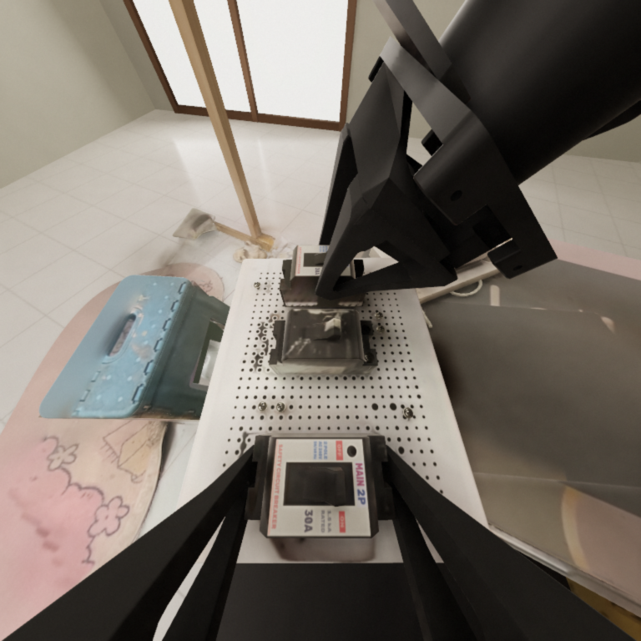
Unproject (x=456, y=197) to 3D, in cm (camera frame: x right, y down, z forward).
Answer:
(3.4, -3.1, 4.7)

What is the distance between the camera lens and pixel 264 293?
0.538ft

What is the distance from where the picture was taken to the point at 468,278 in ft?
0.758

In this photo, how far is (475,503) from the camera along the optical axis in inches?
3.89

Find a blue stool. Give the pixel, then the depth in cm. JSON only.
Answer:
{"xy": [142, 334], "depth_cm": 33.3}

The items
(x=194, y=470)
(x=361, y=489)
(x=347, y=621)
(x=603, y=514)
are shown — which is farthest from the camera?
(x=347, y=621)

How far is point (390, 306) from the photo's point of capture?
15.7 cm

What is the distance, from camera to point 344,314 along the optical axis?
0.110 meters

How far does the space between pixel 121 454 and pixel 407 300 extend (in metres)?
0.937

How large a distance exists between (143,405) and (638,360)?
2.059 feet

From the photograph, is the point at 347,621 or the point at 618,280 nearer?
the point at 618,280

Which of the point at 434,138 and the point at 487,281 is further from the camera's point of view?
the point at 487,281

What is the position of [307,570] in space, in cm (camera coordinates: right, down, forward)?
(-2.2, 42.7, 32.1)

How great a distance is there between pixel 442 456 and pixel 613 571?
163mm

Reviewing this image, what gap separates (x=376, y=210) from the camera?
0.204 ft

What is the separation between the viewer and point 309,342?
0.335 ft

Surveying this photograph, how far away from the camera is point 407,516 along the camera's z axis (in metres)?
0.079

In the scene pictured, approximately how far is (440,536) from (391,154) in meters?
0.115
